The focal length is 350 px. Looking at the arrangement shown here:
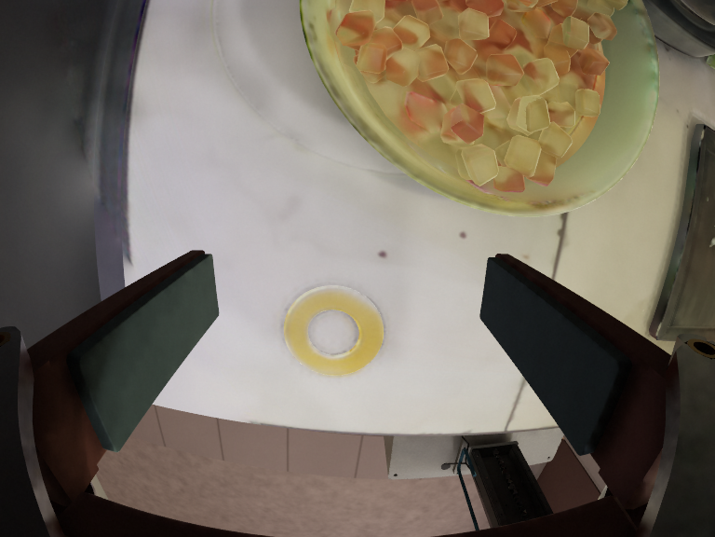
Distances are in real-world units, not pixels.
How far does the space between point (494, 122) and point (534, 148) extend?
3.4 cm

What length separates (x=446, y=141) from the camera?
178 millimetres

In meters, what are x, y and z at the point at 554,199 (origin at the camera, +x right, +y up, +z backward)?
(0.104, 0.036, -0.163)

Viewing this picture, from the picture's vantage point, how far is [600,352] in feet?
0.15

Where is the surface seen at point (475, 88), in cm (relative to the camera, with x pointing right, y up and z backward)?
(6.1, 9.4, -15.9)

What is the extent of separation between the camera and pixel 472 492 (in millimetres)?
1486

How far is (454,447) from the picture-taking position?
0.88m

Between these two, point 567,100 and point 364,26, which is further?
point 567,100

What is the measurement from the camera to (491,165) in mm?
169

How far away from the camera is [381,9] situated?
0.502 ft

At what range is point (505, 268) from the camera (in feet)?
0.28

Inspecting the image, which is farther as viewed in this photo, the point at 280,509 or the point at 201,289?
the point at 280,509

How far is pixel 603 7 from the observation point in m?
0.14

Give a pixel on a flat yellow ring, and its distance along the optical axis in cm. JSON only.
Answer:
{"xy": [294, 321], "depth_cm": 23.8}

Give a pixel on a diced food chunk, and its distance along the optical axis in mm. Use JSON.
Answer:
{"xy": [357, 33], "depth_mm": 147}

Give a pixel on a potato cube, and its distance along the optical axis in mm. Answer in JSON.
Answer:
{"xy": [528, 117], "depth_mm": 159}

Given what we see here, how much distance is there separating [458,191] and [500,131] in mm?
65

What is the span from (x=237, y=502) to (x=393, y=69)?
1.99m

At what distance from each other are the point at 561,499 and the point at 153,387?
1728 mm

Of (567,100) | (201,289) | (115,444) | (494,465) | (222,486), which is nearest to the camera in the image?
(115,444)
